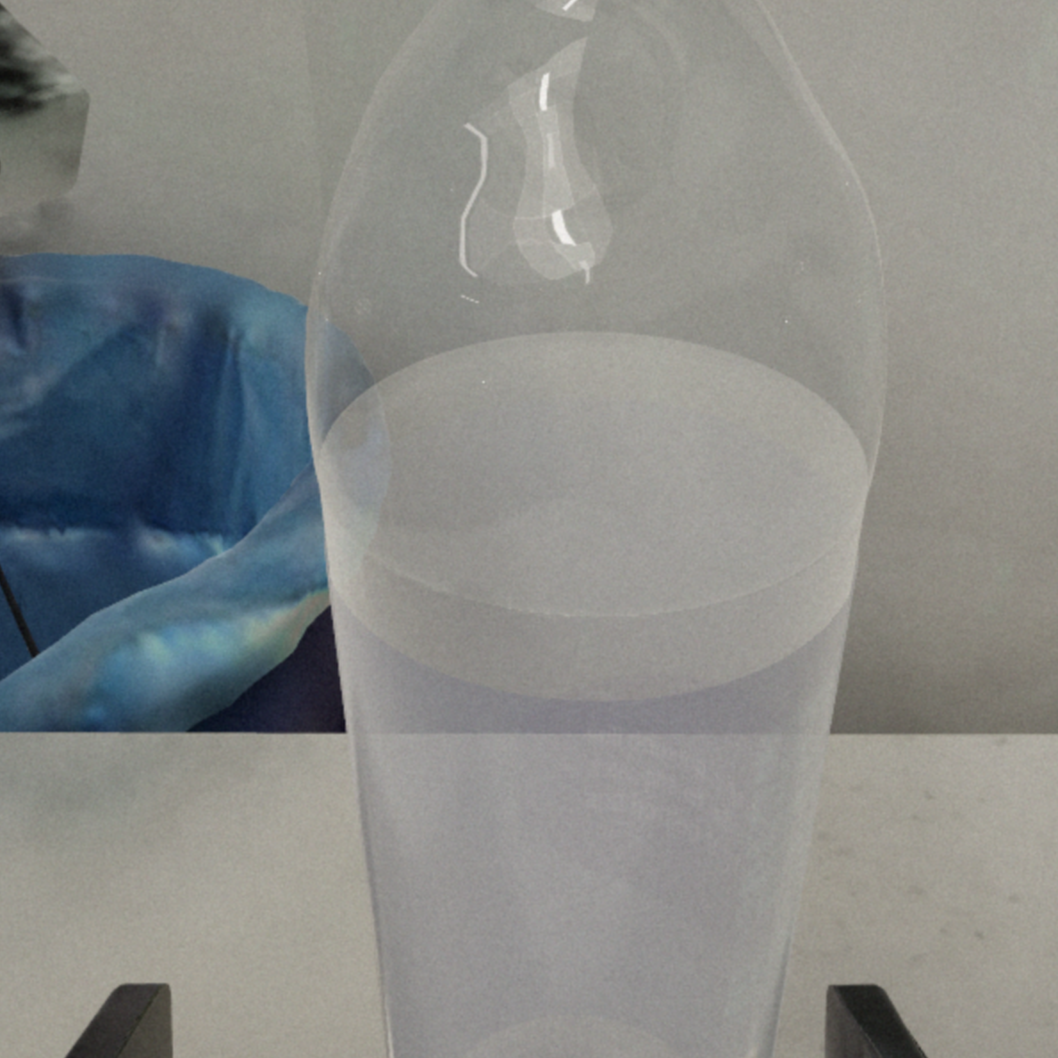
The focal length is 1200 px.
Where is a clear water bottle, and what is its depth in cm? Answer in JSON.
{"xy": [624, 634], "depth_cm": 13.1}
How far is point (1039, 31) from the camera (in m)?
0.500
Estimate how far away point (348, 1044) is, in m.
0.306
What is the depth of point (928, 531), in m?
0.638
